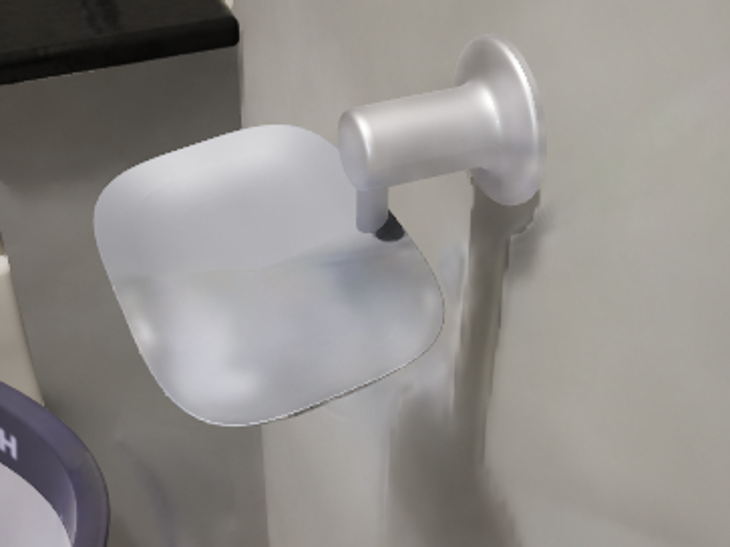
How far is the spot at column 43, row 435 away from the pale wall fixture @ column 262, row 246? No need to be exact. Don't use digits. thirty-seven centimetres
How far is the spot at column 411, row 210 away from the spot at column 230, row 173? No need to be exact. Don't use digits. eight centimetres
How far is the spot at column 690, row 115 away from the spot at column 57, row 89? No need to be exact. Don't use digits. thirty-nine centimetres
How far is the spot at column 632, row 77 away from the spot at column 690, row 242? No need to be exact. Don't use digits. four centimetres
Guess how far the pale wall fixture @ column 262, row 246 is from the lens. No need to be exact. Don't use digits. thirty centimetres
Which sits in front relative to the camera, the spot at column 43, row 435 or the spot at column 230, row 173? the spot at column 230, row 173
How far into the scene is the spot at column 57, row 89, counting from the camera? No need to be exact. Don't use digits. fifty-three centimetres
